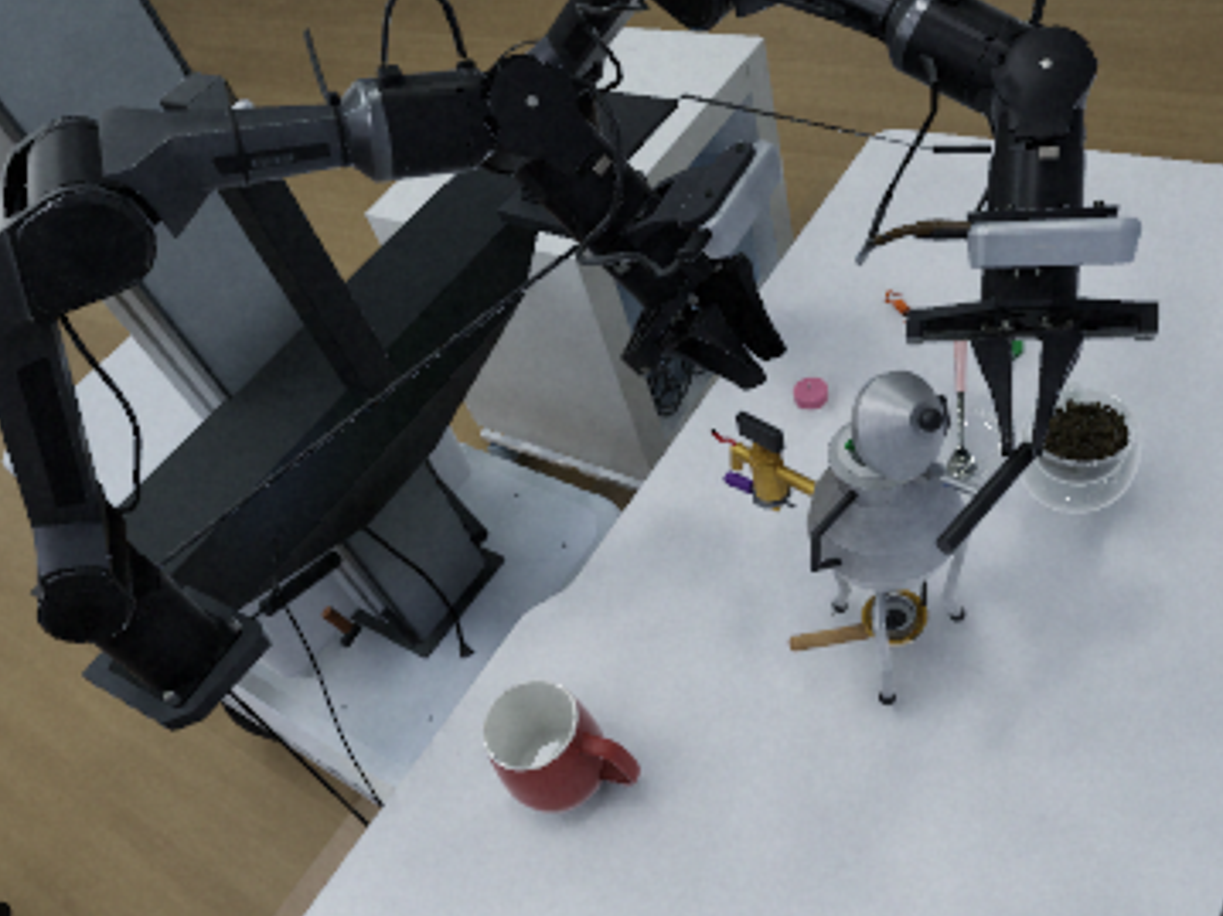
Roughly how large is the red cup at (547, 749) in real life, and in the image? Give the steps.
Physical span ≈ 11.2 cm
Opposite edges: (497, 696), (591, 796)
Apparent span = √((591 − 497)² + (796 − 696)²) = 137 px
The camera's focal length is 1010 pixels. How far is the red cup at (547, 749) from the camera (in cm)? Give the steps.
Depth = focal length × physical span ÷ apparent span = 1010 × 11.2 ÷ 137 = 82.6 cm
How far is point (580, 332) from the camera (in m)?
1.65
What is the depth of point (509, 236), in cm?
111.9
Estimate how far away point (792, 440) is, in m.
1.03
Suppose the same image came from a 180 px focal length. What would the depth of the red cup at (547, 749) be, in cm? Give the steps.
Depth = focal length × physical span ÷ apparent span = 180 × 11.2 ÷ 137 = 14.7 cm
